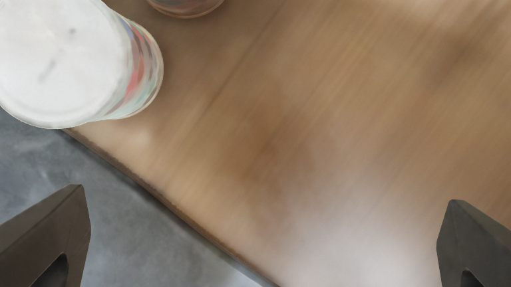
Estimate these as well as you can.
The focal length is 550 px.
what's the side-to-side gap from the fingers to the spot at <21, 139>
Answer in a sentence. With respect to the gripper tips, the lateral displacement of the spot at <21, 139> is 5.7 inches left.
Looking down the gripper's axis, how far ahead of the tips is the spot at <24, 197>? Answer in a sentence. To be level with the spot at <24, 197>, the gripper must still advance 6.3 inches.
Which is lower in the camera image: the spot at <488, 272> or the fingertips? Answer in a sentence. In the camera image, the spot at <488, 272> appears lower than the fingertips.
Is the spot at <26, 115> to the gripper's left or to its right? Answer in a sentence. In this image, the spot at <26, 115> sits on the gripper's left.
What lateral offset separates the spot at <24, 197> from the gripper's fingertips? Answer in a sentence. The TCP must translate sideways to align with the spot at <24, 197>, by 5.7 inches left.
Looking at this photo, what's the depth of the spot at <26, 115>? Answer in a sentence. Relative to the camera, the spot at <26, 115> sits at a depth of 9.3 inches.
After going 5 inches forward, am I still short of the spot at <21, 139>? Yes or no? Yes.
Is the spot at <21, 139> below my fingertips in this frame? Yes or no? No.
